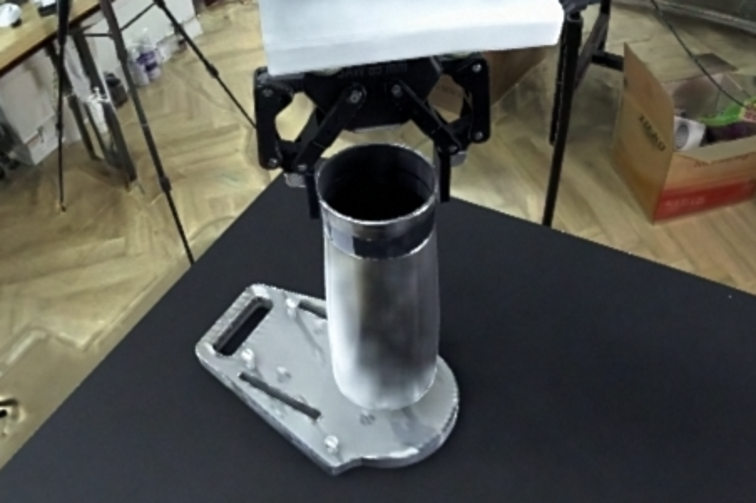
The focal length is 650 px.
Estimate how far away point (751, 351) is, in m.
0.586
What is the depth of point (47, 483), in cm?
59.6
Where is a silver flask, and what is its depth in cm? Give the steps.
Location: (400, 338)
Opposite edges: (324, 276), (438, 276)
Span in pixels = 438 - 324 = 114 px
Real span ≈ 8.3 cm
Depth = focal length * real span / span in pixels = 650 * 8.3 / 114 = 47.3 cm
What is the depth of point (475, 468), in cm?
56.0
